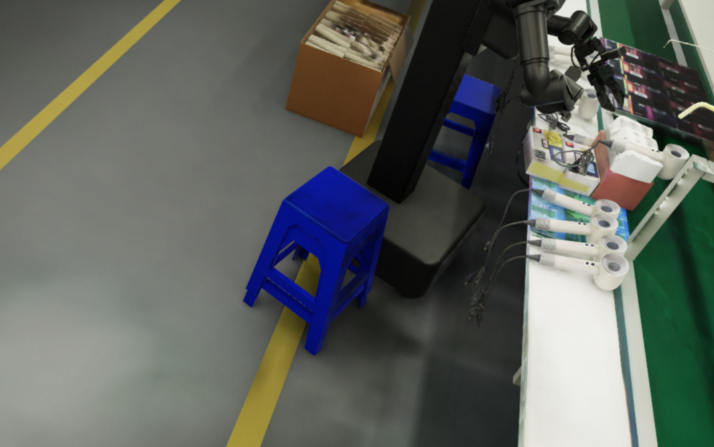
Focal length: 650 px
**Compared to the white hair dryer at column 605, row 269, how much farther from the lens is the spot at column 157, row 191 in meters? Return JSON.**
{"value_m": 1.04}

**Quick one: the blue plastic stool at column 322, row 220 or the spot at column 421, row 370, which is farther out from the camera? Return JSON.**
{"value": "spot at column 421, row 370"}

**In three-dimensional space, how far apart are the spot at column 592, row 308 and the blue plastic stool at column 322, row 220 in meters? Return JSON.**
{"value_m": 0.90}

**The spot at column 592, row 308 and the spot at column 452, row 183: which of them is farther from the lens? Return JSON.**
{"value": "spot at column 452, row 183"}

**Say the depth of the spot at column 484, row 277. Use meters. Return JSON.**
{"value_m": 3.10}

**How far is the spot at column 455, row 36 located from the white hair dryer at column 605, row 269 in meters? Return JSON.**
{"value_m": 0.95}

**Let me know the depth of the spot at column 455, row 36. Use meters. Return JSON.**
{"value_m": 2.29}

